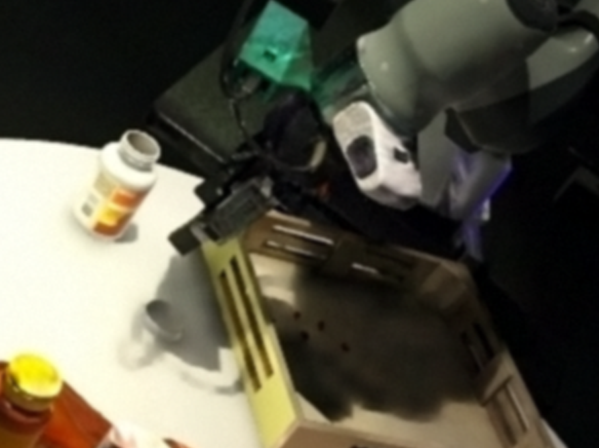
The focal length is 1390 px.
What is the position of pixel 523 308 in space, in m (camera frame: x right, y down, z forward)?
(0.281, 0.108, 1.796)

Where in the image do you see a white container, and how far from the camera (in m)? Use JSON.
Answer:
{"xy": [125, 172], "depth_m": 1.218}

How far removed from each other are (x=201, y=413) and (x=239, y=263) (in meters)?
0.167

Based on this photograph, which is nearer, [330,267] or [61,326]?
[61,326]

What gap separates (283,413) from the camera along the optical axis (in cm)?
114.8

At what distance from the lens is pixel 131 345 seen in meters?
1.172

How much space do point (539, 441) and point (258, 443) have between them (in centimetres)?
29.6

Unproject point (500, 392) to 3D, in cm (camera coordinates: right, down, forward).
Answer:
(19.4, 16.4, 137.5)

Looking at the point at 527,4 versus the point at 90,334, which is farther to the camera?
the point at 90,334

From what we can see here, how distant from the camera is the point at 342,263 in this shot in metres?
1.407

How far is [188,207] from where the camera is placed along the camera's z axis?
4.513ft

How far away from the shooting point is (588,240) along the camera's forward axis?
2.066m

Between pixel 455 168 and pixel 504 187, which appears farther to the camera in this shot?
pixel 504 187

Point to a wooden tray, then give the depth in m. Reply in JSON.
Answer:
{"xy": [340, 408], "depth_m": 1.261}

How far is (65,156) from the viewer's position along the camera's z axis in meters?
1.326

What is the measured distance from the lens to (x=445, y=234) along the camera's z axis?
1782 mm

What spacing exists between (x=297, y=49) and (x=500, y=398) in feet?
1.481

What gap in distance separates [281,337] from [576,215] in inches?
35.52

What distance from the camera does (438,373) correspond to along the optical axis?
139.1 cm
